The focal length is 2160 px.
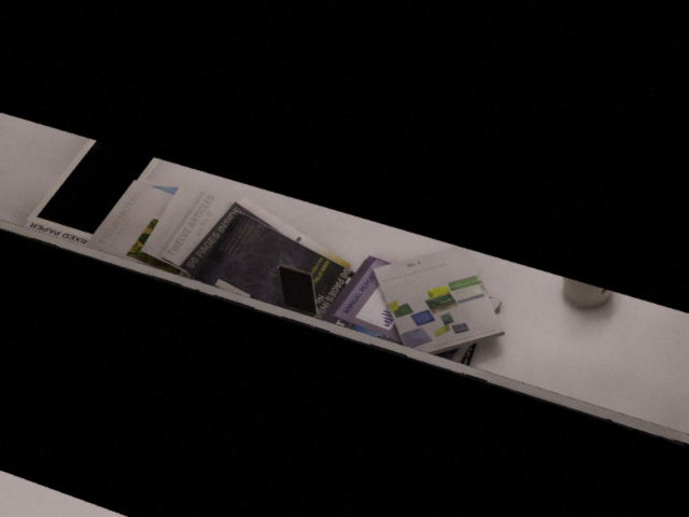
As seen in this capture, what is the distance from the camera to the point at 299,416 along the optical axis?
4617 millimetres

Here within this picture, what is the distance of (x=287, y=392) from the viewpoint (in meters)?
4.573

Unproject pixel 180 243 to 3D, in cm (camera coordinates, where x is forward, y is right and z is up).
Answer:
(457.7, -34.8, 3.1)

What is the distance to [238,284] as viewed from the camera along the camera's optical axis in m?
4.514

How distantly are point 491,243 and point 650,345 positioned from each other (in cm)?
62.3

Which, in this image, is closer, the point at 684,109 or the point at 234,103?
the point at 684,109

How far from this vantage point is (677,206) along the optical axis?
11.907ft

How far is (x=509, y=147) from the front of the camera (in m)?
3.716

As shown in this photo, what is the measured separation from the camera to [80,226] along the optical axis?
17.137 feet

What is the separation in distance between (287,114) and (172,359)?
93.9 centimetres

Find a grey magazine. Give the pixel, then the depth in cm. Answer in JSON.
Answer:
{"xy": [158, 243], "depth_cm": 457.6}

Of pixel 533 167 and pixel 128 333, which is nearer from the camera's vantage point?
pixel 533 167

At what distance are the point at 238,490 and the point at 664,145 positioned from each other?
5.774 ft

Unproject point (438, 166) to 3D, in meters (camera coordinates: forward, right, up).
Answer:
(3.837, 0.167, 0.163)

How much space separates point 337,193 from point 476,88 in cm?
46.9

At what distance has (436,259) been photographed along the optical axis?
14.933 feet

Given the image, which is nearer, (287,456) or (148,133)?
(148,133)

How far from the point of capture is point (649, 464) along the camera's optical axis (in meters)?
4.171
